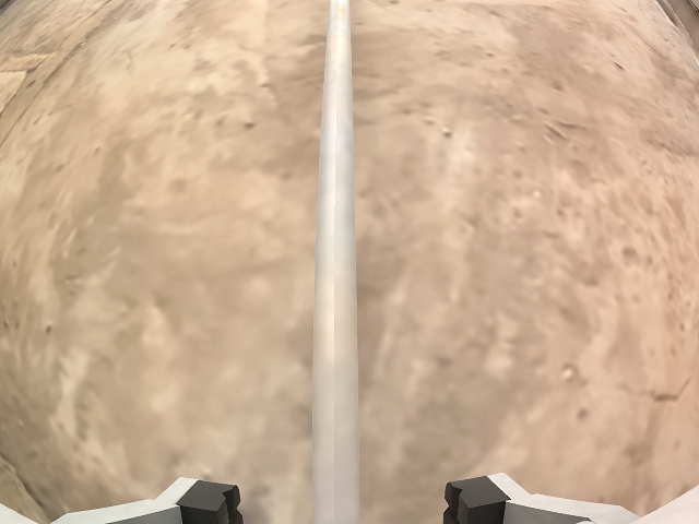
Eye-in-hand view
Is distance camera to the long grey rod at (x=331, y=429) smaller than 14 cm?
Yes.
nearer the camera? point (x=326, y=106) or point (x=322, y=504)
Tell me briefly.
Point (x=322, y=504) is in front.
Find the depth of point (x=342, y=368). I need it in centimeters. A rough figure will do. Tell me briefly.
Depth: 8 cm.
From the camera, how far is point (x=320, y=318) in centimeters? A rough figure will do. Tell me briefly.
The camera is 9 cm from point (x=320, y=318).
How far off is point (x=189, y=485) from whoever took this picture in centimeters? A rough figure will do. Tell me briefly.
The camera is 7 cm from point (x=189, y=485).
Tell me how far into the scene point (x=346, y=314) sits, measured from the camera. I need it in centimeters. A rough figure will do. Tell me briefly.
The camera is 9 cm from point (x=346, y=314).
